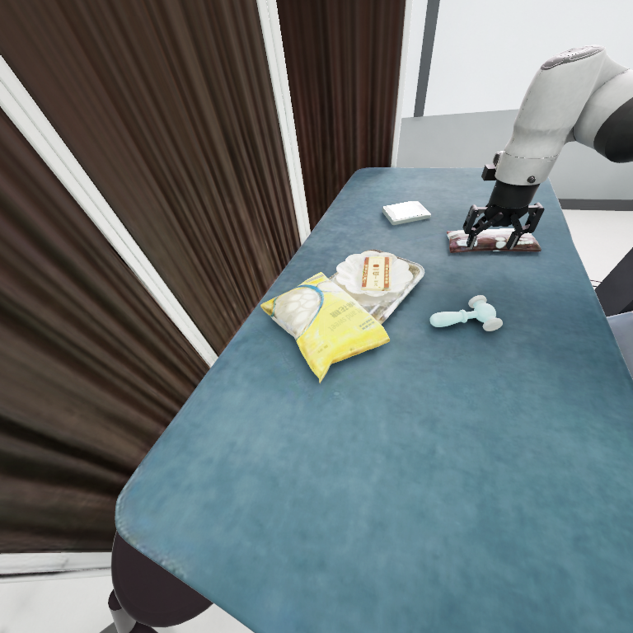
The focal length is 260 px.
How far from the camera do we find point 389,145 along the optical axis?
1.108 meters

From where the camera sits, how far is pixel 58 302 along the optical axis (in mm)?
486

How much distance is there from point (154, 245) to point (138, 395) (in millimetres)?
393

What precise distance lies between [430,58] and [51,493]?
2.678 m

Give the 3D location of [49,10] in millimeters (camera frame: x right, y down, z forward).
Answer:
(-411, -471, 394)

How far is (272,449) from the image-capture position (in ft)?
1.349

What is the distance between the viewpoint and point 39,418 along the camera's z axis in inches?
19.34

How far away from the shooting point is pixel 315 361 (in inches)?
18.60

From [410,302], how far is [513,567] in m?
0.433

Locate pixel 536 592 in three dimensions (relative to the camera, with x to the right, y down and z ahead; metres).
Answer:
(0.239, 0.300, 0.279)

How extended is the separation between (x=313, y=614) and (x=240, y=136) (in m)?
0.935

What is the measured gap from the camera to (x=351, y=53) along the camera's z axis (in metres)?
0.944

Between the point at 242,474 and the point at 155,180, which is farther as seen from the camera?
the point at 155,180

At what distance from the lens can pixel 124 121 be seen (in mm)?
508

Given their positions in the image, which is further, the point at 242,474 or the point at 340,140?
the point at 340,140

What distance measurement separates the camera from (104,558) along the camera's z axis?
656 mm

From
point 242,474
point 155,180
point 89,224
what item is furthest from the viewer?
point 155,180
